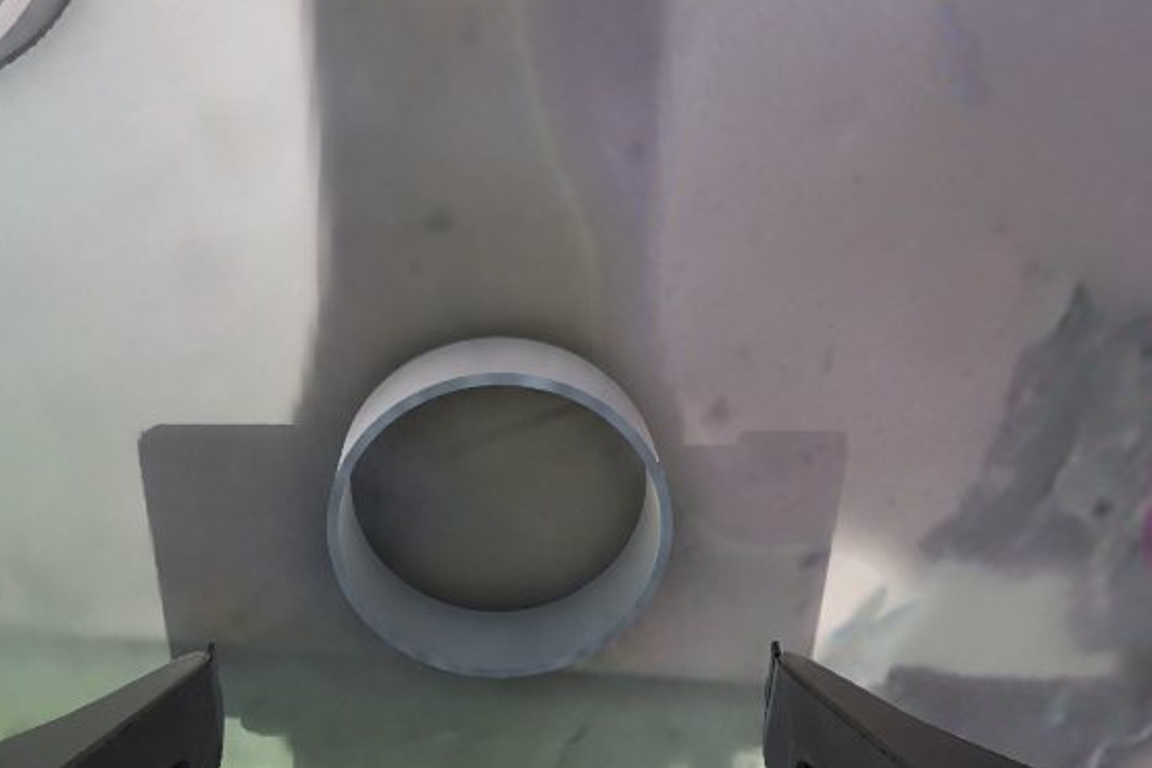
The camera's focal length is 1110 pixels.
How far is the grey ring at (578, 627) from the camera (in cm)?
20.4
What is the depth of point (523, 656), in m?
0.210
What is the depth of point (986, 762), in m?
0.115
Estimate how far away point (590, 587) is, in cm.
22.0
